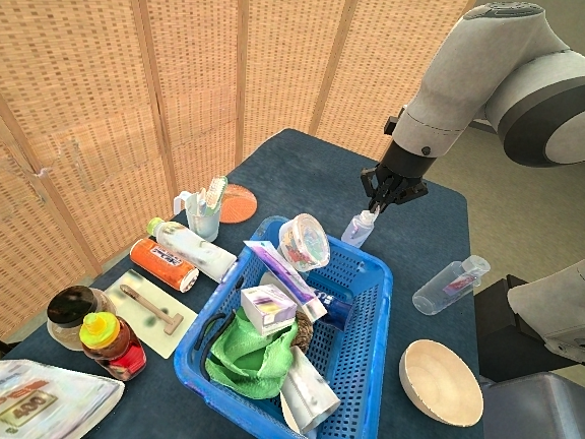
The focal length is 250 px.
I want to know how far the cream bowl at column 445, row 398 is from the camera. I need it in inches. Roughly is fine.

It's about 18 in away.

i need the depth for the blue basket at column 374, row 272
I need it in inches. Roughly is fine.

Roughly 21 in from the viewpoint.

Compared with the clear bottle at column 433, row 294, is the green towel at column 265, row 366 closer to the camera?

yes

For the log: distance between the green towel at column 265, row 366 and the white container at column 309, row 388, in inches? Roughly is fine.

Close to 3 in.

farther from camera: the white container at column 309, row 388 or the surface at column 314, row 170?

That would be the surface at column 314, row 170.

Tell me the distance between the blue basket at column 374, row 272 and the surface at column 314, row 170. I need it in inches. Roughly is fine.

Approximately 19 in.

